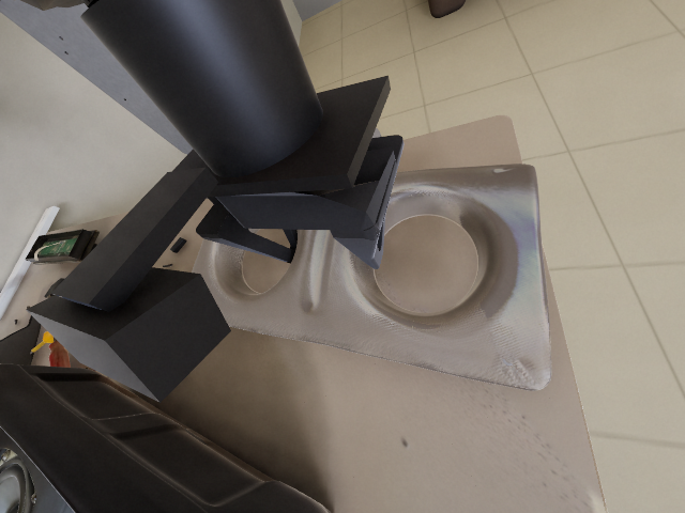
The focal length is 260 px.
Question: Under 30 cm from the camera, pixel (405, 398)? True or false?
Answer: True

Question: Figure out whether the white cable trunking strip seen at (18, 275) or pixel (427, 332) is nearer the camera. Tell me briefly.
Answer: Looks like pixel (427, 332).

Question: Need to know how much deeper pixel (243, 407) is than pixel (510, 398). Tell me briefly.
Answer: Pixel (243, 407) is 7.0 cm farther back.

Question: distance camera pixel (198, 202)
Tell me briefly.
Answer: It's roughly 8.0 cm from the lens.

Question: Which is nearer to us in this shot, pixel (153, 251) or pixel (407, 433)? Tell me briefly.
Answer: Pixel (153, 251).

